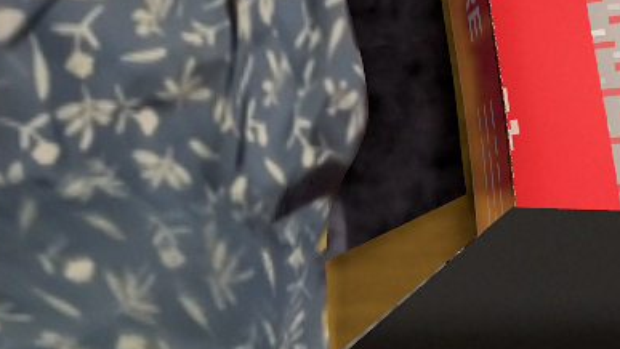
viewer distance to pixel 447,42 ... 0.332 m
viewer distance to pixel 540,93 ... 0.277 m
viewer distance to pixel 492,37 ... 0.283 m
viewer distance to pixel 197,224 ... 0.278 m
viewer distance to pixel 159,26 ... 0.269 m
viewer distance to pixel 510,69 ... 0.278 m
